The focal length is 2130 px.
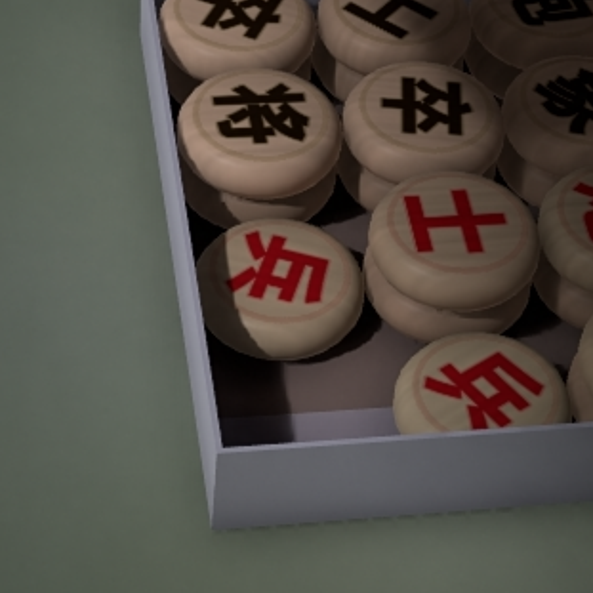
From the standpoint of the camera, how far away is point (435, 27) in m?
0.360

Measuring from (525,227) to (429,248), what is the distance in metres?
0.016

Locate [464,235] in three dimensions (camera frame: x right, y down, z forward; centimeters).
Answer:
(2.6, -0.9, 32.5)

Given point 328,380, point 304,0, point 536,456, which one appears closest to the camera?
point 536,456

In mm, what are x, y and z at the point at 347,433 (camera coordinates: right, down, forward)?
(8, 20, 318)

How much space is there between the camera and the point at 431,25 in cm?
36.0

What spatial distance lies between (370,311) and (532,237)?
0.029 metres

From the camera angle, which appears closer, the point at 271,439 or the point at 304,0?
the point at 271,439

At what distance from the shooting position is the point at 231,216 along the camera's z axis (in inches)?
13.41

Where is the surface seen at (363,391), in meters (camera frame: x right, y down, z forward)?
(0.010, 0.014, 0.324)

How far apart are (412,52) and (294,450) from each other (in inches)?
3.51

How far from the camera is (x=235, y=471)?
296 mm

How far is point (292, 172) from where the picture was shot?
13.17 inches

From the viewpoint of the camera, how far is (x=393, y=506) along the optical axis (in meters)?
0.307

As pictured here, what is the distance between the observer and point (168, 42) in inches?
14.02

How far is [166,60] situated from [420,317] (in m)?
0.070

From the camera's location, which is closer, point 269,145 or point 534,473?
point 534,473

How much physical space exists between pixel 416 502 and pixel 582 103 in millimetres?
79

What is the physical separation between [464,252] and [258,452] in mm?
50

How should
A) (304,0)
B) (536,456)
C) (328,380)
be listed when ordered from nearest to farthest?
(536,456) → (328,380) → (304,0)

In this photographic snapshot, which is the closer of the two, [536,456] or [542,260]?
[536,456]

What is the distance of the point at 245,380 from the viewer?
32.4cm

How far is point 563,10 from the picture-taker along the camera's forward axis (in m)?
0.365
